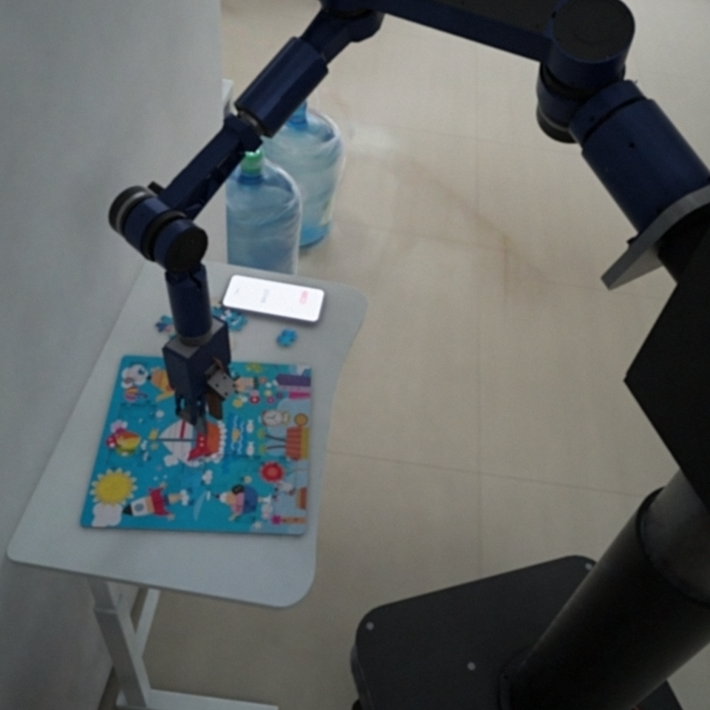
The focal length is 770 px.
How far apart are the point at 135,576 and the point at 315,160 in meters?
1.601

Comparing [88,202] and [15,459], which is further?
[88,202]

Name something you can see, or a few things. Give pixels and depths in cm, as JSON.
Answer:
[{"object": "blue cartoon puzzle board", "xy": [257, 489], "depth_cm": 111.0}, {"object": "phone", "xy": [285, 299], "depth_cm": 135.0}]

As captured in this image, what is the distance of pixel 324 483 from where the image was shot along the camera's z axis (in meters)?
2.019

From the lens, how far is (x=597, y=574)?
3.278ft

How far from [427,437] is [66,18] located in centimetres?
148.7

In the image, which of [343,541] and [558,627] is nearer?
[558,627]

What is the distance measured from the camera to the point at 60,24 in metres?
0.902

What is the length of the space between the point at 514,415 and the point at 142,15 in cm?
149.1

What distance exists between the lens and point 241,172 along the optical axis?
7.002ft

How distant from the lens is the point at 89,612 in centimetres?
143.9

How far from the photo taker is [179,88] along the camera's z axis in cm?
140.3

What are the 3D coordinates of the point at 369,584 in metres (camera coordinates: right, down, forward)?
(0.034, 0.544, 1.855)

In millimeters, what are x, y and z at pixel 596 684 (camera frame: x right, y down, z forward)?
(329, 448, 1060)

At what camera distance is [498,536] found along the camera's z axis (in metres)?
1.972

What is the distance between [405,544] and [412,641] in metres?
0.546

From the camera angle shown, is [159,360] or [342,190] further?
[342,190]

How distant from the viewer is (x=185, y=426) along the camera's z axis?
1166 mm
